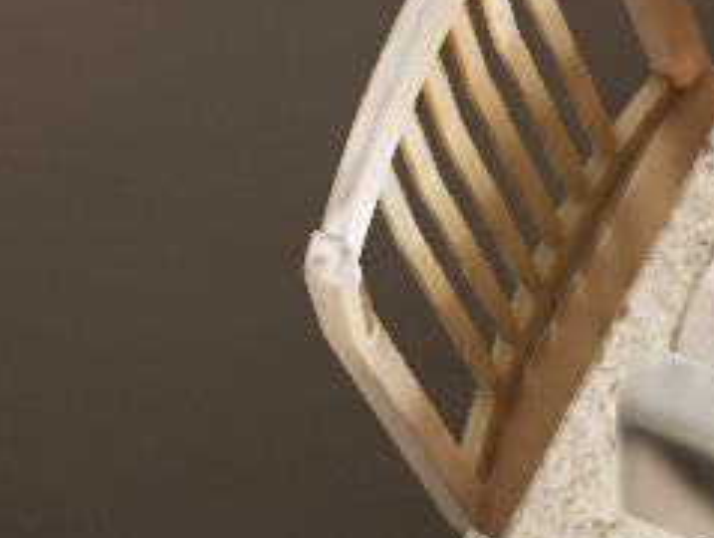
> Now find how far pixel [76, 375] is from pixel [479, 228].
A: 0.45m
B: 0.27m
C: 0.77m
A: 0.45m
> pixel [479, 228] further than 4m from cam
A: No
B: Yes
A: No
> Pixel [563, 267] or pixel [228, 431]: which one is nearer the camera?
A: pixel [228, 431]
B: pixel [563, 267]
B: pixel [563, 267]
